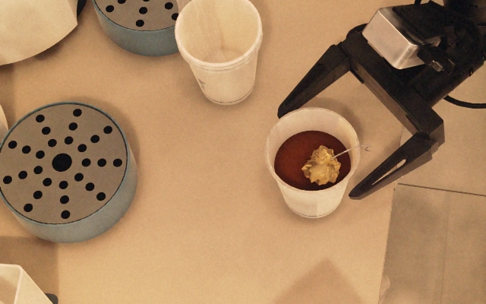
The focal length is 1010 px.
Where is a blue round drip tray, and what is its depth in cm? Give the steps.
Position in the image: (42, 172)
Edges: (68, 101), (68, 243)
Span in pixels = 243 - 101 = 142 px
Actual span ≈ 12.3 cm
Depth = focal length × actual span / span in pixels = 1010 × 12.3 / 142 = 87.5 cm
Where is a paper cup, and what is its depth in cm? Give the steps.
Position in the image: (309, 185)
Edges: (284, 200), (336, 113)
Span in pixels = √((336 - 284)² + (200 - 113)²) = 101 px
Actual span ≈ 8.7 cm
Depth = focal length × actual span / span in pixels = 1010 × 8.7 / 101 = 87.0 cm
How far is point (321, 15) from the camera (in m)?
0.957
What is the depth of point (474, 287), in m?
1.750
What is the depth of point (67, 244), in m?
0.880
